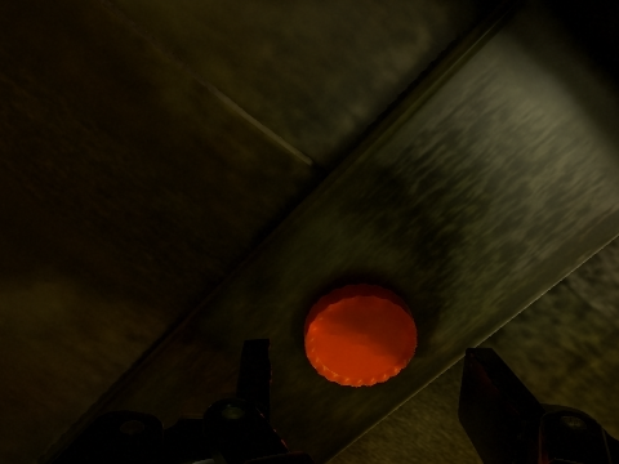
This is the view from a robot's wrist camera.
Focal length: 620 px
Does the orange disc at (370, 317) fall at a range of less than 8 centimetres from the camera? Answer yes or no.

no

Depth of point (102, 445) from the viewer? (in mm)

105 millimetres

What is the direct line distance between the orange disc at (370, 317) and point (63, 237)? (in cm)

8.8 centimetres

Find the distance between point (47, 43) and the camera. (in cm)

14.7 centimetres

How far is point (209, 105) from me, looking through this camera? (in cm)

15.6 centimetres

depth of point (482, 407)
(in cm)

15.2 centimetres

